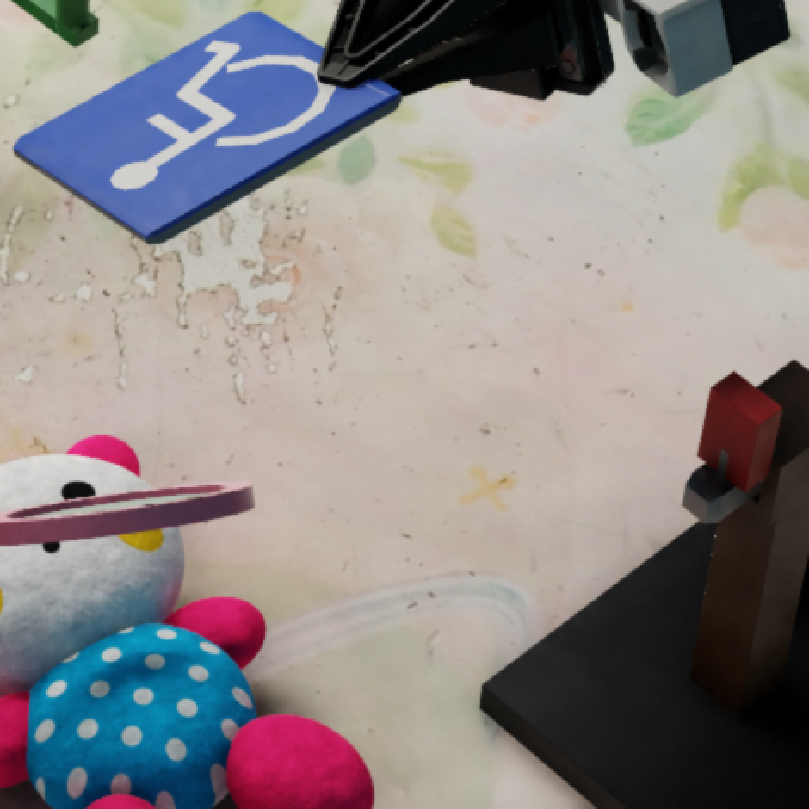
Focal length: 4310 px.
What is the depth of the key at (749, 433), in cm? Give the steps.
True span ≈ 2.5 cm
Edge pixels: (704, 423), (776, 439)
Span in pixels = √((776 - 704)² + (439 - 423)²) = 74 px
Depth = focal length × true span / span in pixels = 4310 × 2.5 / 74 = 145.6 cm
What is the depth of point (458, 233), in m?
1.72
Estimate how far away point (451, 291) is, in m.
1.70
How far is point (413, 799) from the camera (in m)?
1.52
